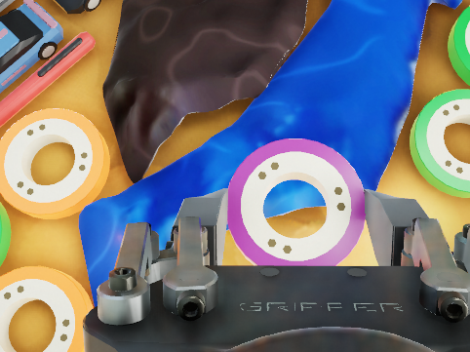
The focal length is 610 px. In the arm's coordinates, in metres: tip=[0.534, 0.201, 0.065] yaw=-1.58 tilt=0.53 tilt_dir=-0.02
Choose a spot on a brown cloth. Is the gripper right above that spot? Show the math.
Brown cloth: at (193, 46)
Spot straight below the gripper: (289, 222)
Offset right in the picture ≈ -0.047 m
Offset up in the picture ≈ 0.080 m
Picture right, in the arm's axes = (cos(yaw), sin(yaw)) = (cos(-1.58), sin(-1.58)) = (-0.009, -1.000)
Picture up, in the arm's axes = (-sin(yaw), cos(yaw)) = (1.000, -0.009)
Move = offset right · picture right + offset up · picture up = -0.047 · (-0.009, -1.000) + 0.080 · (1.000, -0.009) = (0.080, 0.046) m
Goal = tip + move = (0.534, 0.201) + (0.080, 0.046) = (0.614, 0.247) m
Length of the move = √(0.080² + 0.046²) = 0.092 m
Lined up (within 0.02 m)? 0.092 ≥ 0.02, so no
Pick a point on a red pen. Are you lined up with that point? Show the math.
Red pen: at (58, 65)
Spot straight below the gripper: (289, 222)
Offset right in the picture ≈ -0.116 m
Offset up in the picture ≈ 0.076 m
Picture right, in the arm's axes = (cos(yaw), sin(yaw)) = (cos(-1.58), sin(-1.58)) = (-0.009, -1.000)
Picture up, in the arm's axes = (-sin(yaw), cos(yaw)) = (1.000, -0.009)
Move = offset right · picture right + offset up · picture up = -0.116 · (-0.009, -1.000) + 0.076 · (1.000, -0.009) = (0.077, 0.115) m
Goal = tip + move = (0.534, 0.201) + (0.077, 0.115) = (0.611, 0.316) m
Length of the move = √(0.077² + 0.115²) = 0.138 m
Lined up (within 0.02 m)? 0.138 ≥ 0.02, so no
